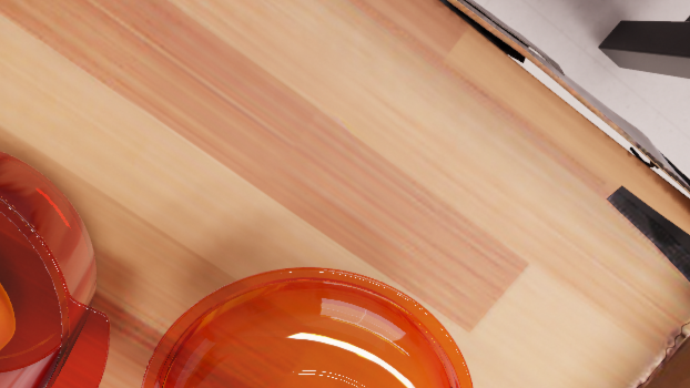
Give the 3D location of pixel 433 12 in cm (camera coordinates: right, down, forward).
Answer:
(2.5, -5.2, 19.9)

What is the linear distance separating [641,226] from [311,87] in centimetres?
11.4

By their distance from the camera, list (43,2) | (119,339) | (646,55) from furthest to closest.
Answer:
(646,55) > (119,339) > (43,2)

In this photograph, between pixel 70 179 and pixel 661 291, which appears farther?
pixel 661 291

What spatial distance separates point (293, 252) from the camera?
0.702 ft

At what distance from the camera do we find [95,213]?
0.675 ft

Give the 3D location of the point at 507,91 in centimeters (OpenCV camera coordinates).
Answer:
(4.8, -3.0, 20.6)

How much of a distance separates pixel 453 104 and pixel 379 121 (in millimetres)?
22

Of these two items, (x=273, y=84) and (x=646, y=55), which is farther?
(x=646, y=55)

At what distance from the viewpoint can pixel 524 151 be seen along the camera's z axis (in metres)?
0.21

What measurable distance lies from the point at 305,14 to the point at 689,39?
1.647 feet

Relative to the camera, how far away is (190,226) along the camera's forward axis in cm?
20.9

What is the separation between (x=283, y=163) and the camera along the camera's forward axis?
0.677ft

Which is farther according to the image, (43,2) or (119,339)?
(119,339)

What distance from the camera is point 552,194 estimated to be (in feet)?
0.71

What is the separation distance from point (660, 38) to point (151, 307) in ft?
1.88

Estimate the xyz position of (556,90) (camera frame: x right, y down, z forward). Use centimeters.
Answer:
(22.5, -11.0, 74.9)

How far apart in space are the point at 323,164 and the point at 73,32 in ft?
0.27

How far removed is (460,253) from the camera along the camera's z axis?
0.717 ft

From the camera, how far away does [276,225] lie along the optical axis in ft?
0.69

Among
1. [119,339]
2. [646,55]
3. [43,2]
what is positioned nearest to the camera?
[43,2]

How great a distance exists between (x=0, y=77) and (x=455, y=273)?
0.495 ft

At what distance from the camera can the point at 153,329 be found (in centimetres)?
21.7
